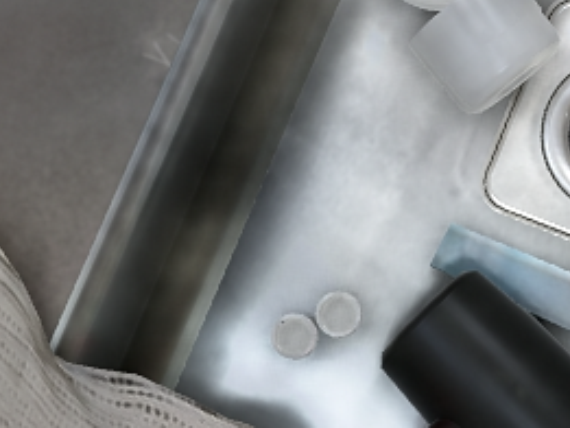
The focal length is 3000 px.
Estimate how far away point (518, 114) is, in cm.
127.7
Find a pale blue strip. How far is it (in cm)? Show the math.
Location: (496, 260)
Opposite edges: (532, 313), (554, 265)
Span in the image = sqrt((554 - 532)^2 + (313 - 265)^2) = 53 px
True span: about 2.2 cm
Distance from the camera = focal length * true span / span in the image = 3000 * 2.2 / 53 = 124.5 cm
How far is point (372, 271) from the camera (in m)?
1.263
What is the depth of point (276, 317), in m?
1.259
